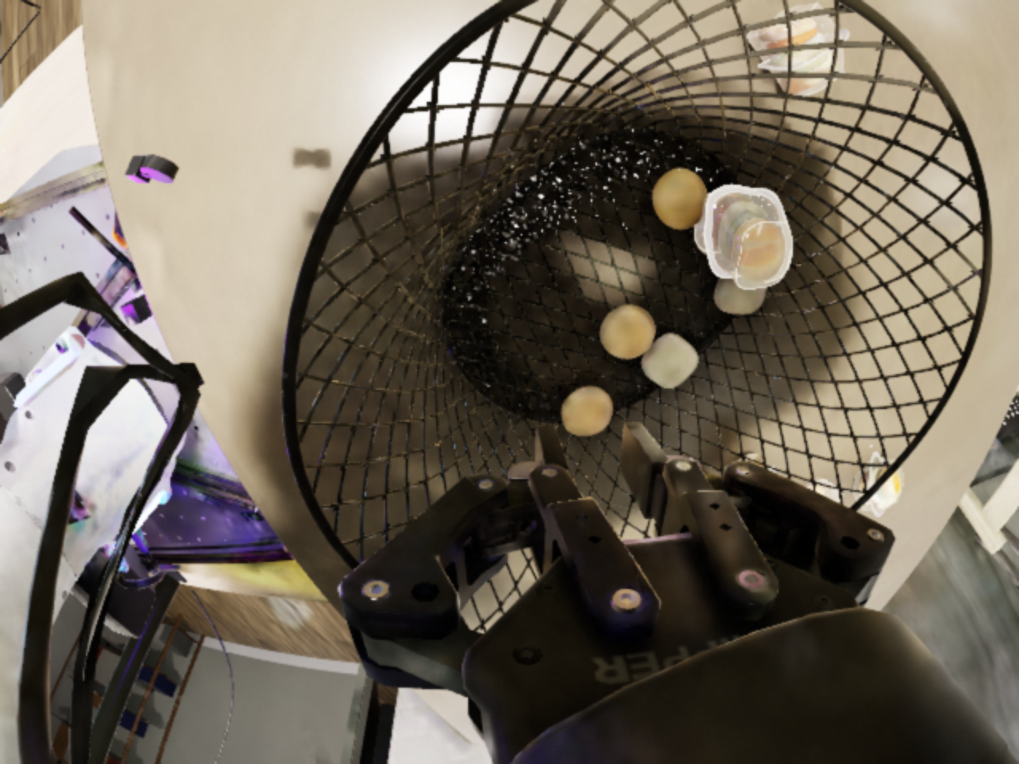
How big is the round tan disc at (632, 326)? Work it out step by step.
Actual size ≈ 2.3 cm
Opposite edges: (608, 351), (647, 312)
Size in pixels = √((647 − 608)² + (351 − 312)²) = 55 px
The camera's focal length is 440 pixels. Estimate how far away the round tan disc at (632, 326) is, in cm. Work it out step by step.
Depth = focal length × actual size ÷ size in pixels = 440 × 2.3 ÷ 55 = 18.4 cm
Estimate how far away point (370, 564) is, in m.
0.084
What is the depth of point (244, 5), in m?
0.109
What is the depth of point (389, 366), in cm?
19.9
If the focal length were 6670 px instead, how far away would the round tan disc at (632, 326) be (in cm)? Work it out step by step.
Depth = focal length × actual size ÷ size in pixels = 6670 × 2.3 ÷ 55 = 278.9 cm
